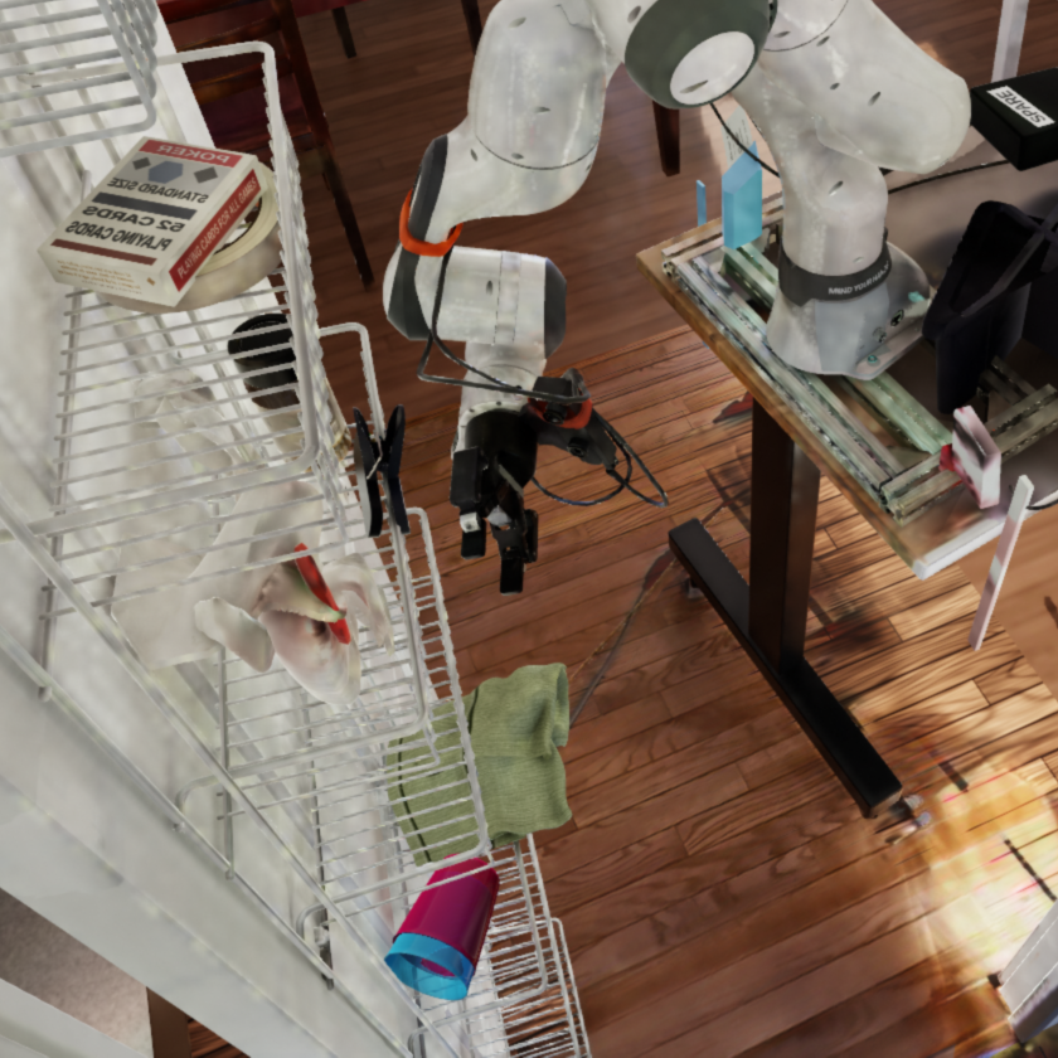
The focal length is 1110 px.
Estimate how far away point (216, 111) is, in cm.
244.3
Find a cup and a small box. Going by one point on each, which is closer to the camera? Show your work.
Cup: at (401, 950), depth: about 92.9 cm
Small box: at (1043, 120), depth: about 132.0 cm
Depths: 92.9 < 132.0
Closer: cup
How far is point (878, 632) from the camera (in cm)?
204.7
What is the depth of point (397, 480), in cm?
62.1
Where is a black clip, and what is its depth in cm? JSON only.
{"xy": [381, 456], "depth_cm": 60.9}
